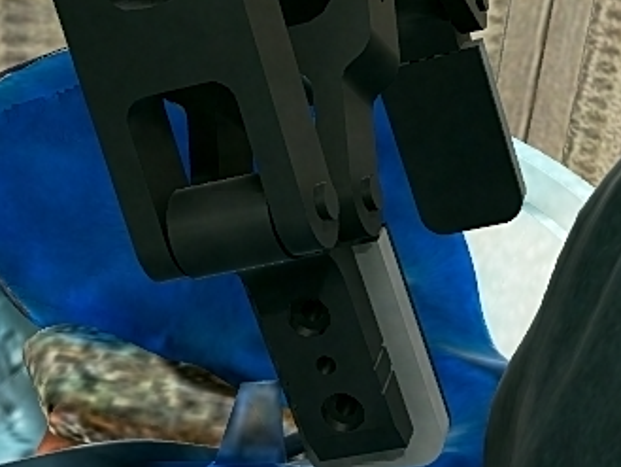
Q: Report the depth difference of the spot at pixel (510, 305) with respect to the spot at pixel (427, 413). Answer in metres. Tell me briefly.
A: My estimate is 0.311 m.
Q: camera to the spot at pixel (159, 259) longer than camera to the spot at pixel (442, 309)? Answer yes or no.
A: no
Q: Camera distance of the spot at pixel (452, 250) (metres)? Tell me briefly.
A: That's 0.491 m.
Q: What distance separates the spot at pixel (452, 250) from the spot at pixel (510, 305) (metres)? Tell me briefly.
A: About 0.058 m, straight-line.
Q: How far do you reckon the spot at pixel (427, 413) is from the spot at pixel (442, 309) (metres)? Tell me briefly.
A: They're about 0.243 m apart.
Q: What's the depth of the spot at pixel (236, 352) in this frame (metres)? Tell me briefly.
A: About 0.479 m.
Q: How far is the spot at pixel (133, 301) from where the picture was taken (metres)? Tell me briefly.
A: I'd estimate 0.500 m.
